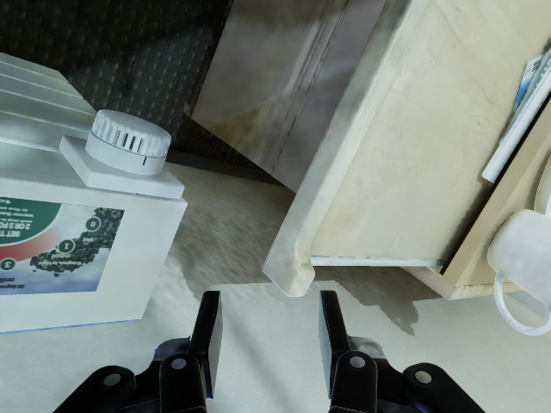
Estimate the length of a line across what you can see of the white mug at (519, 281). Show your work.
Physical span ≈ 13.2 cm
Opposite edges: (519, 211), (519, 331)
Span in pixels = 331 - 211 = 120 px
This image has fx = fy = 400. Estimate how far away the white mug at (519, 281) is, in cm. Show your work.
Depth = focal length * physical span / span in pixels = 400 * 13.2 / 120 = 44.0 cm
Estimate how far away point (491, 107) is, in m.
0.39
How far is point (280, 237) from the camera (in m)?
0.31
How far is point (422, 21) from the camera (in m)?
0.27
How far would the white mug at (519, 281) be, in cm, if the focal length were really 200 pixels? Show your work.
Depth = focal length * physical span / span in pixels = 200 * 13.2 / 120 = 22.0 cm
